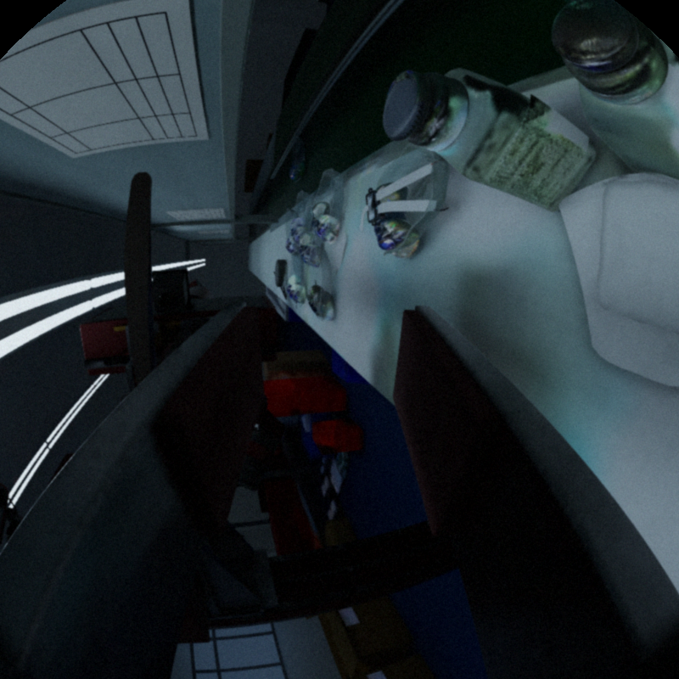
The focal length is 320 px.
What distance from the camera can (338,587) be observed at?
519 mm

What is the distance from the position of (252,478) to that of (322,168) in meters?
0.715

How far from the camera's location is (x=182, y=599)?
0.089 feet

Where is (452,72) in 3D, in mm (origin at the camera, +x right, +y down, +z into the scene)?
(60, -147, 123)

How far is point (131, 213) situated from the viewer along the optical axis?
0.118m

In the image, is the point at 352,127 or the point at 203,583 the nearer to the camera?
the point at 203,583

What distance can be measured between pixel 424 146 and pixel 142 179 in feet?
0.458

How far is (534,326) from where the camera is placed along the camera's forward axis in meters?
0.203

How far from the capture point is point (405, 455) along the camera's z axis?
72.63 inches

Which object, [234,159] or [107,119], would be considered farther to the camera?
[234,159]

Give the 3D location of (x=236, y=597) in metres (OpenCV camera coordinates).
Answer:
(-0.178, 0.432, 0.391)

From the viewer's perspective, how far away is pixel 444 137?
0.131m

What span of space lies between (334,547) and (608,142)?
761mm

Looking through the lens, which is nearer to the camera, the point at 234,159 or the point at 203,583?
the point at 203,583

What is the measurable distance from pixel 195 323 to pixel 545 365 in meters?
0.248

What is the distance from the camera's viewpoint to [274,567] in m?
0.545

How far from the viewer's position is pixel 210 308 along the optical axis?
9.21 inches
